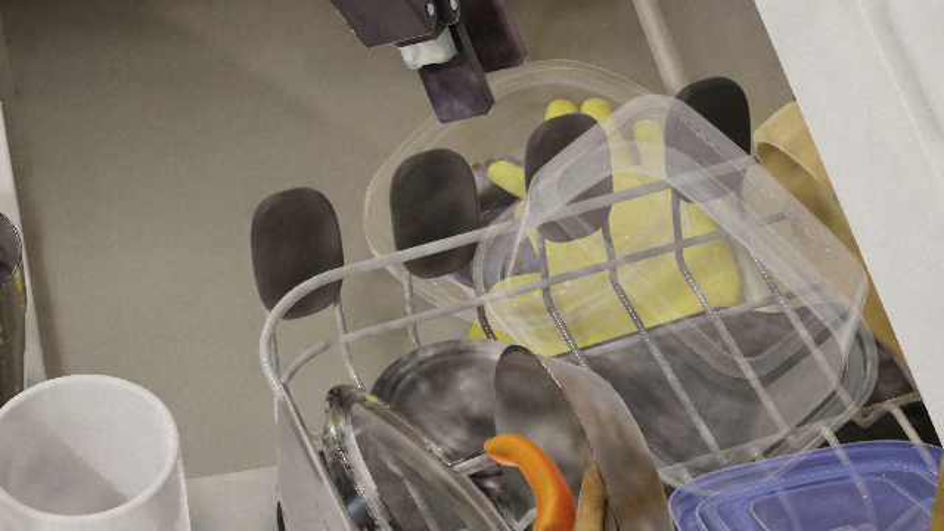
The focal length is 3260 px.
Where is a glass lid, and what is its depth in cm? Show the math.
Position in the image: (397, 471)
Edges: (326, 457), (551, 457)
Apparent span = 551 - 326 = 225 px
Real span ≈ 8.7 cm
Depth = focal length × real span / apparent span = 3260 × 8.7 / 225 = 126.1 cm
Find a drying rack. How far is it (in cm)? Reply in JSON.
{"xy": [279, 244], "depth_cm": 131.2}
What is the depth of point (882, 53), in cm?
90.8
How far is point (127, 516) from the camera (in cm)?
124.8
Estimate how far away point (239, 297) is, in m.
1.790
